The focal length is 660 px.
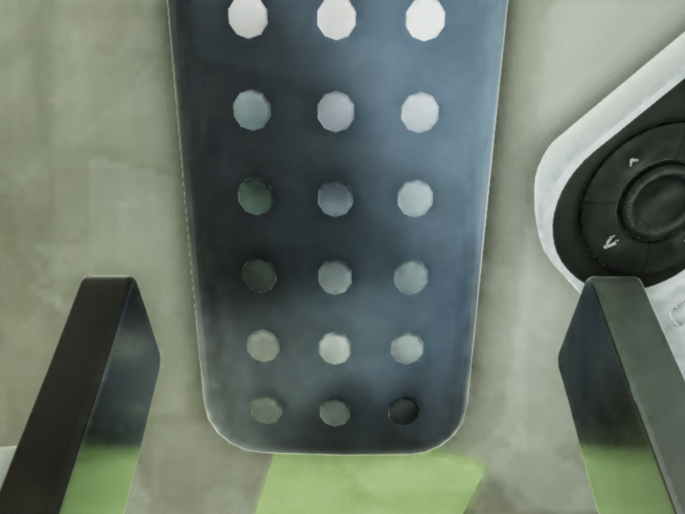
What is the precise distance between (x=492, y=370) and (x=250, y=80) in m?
0.087

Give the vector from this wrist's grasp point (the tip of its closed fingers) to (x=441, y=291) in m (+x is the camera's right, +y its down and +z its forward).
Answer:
(0.016, 0.001, 0.018)

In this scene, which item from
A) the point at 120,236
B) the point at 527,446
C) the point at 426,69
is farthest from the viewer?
the point at 527,446

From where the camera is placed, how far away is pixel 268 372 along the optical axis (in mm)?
132

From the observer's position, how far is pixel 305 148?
114mm

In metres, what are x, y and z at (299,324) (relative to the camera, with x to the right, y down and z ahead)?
(-0.008, 0.013, 0.127)

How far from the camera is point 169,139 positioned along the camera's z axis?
13.3 cm

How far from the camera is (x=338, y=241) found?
0.121 metres

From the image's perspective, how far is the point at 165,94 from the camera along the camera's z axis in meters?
0.130

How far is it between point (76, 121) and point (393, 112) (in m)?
0.065

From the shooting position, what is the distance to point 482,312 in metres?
0.149

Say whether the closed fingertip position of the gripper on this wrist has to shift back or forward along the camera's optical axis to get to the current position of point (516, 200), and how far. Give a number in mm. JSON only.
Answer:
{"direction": "forward", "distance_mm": 31}

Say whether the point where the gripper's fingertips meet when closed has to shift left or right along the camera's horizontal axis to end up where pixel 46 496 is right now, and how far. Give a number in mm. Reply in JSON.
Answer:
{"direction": "left", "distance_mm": 34}

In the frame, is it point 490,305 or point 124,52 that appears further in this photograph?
point 490,305

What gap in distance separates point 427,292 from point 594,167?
3.7 centimetres

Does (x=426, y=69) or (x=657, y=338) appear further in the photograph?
(x=426, y=69)

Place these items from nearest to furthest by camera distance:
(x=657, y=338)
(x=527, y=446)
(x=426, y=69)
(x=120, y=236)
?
(x=657, y=338), (x=426, y=69), (x=120, y=236), (x=527, y=446)

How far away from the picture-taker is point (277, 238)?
12.0cm

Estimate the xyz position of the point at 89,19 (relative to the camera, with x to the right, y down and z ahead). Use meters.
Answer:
(-0.048, -0.045, 0.125)

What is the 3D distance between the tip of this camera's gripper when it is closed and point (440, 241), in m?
0.022

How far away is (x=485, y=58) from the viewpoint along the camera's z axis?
108mm

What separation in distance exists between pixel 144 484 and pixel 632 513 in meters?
0.125

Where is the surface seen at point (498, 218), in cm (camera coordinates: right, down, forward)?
(3.3, -0.8, 14.0)

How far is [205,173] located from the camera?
0.379 feet

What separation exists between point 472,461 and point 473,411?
1.5cm

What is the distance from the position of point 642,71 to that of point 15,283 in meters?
0.133

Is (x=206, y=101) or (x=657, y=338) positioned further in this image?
(x=206, y=101)
